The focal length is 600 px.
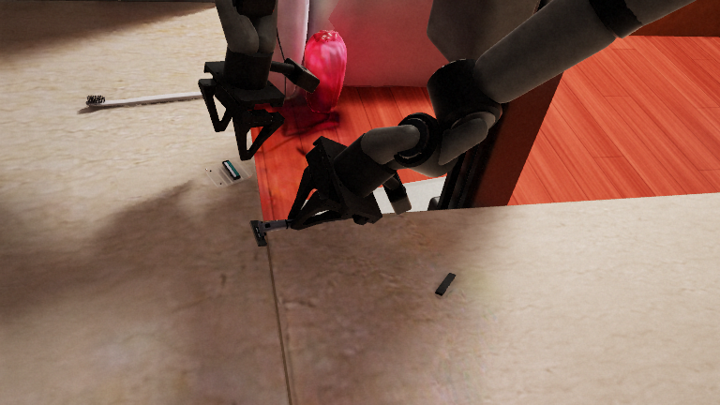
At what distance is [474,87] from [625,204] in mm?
484

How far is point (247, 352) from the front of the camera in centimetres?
66.0

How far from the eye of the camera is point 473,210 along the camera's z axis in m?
0.876

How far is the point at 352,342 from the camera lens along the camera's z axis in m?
0.686

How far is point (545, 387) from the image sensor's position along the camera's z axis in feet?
2.223

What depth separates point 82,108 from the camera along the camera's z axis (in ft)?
3.032

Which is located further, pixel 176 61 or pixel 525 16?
pixel 176 61

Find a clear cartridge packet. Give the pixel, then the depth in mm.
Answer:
(220, 172), 860 mm

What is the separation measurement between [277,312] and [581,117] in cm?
185.6

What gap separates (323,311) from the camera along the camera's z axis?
0.712 meters

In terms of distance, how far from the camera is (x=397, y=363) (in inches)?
26.56

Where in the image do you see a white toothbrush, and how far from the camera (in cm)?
(179, 95), 96.9 cm

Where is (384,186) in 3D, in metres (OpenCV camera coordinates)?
(0.030, -0.020, 0.731)

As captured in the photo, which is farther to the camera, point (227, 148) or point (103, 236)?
point (227, 148)

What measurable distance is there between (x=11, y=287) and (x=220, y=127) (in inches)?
12.85

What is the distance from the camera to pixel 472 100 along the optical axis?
1.860 feet

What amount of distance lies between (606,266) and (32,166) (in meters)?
0.801

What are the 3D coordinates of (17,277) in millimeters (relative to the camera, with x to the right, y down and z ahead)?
(-394, 87, 688)

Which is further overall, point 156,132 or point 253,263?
point 156,132
